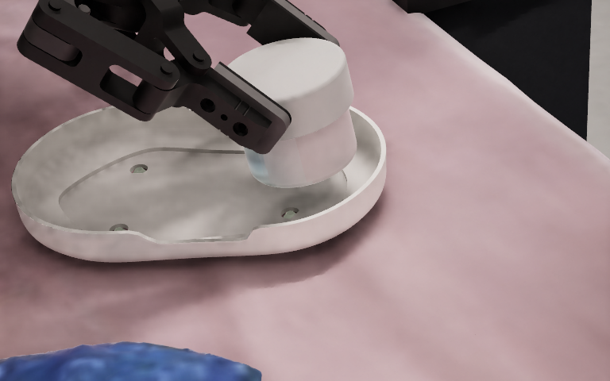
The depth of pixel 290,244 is 20.0 inches.
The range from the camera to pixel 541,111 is 23.5 inches.
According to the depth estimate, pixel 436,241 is 20.4 inches from the camera.
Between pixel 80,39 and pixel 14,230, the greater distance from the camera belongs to pixel 14,230.
